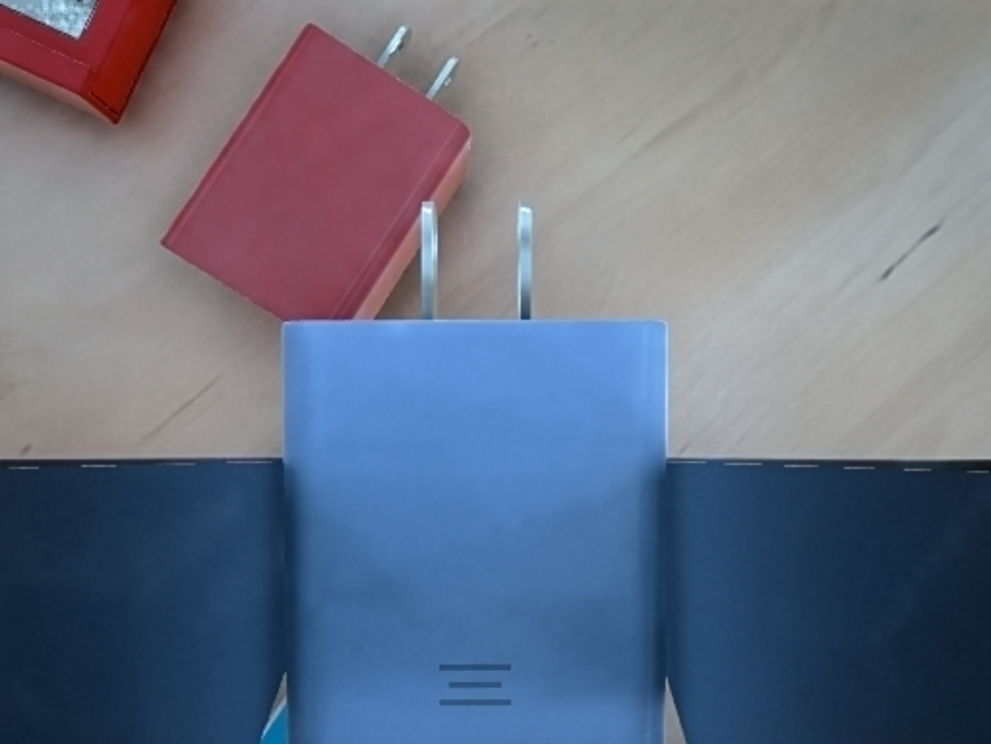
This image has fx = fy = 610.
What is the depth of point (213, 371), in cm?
14.7
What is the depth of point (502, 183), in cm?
15.4
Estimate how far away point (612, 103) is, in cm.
15.7
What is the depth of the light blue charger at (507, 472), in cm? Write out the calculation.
True size ≈ 4.3 cm
Endpoints: (285, 472), (665, 472)
Apparent size = 665 - 285 = 380 px
Distance from the camera = focal length · true size / apparent size = 610 · 4.3 / 380 = 6.9 cm
